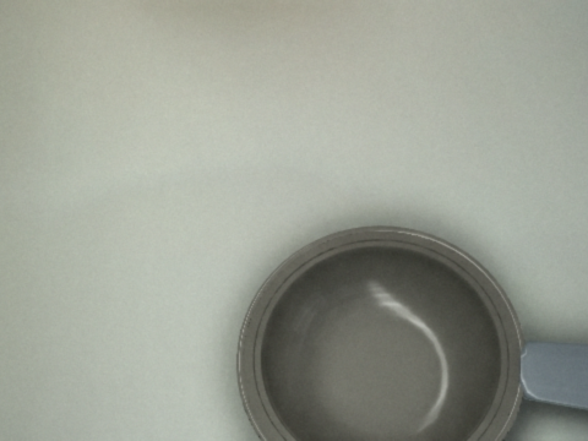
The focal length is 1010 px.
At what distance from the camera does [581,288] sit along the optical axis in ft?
0.737

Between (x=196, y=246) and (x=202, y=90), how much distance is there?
0.149 feet

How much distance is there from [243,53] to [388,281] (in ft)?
0.259

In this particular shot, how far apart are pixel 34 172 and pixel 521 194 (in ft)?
0.397

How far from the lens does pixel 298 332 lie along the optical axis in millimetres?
221

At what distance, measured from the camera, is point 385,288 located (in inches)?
8.85

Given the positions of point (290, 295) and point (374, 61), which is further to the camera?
point (374, 61)

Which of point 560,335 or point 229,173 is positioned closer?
point 560,335

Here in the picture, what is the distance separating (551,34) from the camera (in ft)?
0.845

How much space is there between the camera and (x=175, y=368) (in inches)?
8.92

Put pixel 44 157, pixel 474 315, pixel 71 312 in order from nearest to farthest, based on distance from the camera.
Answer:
1. pixel 474 315
2. pixel 71 312
3. pixel 44 157

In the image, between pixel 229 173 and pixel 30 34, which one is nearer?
pixel 229 173

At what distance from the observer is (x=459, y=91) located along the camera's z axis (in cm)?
25.3

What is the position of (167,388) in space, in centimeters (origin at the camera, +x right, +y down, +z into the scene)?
(-2.8, 3.8, 22.4)

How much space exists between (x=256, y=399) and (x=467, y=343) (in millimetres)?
48

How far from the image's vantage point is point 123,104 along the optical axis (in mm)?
262

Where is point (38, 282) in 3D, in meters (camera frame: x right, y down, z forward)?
(-0.061, 0.015, 0.240)

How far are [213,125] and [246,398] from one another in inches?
3.12

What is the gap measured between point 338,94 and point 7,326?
9.9 centimetres

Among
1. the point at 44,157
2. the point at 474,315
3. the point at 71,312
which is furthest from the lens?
the point at 44,157

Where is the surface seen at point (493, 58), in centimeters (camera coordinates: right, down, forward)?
(5.1, -4.1, 25.6)

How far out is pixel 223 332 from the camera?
22.9 centimetres

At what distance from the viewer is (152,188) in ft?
0.818
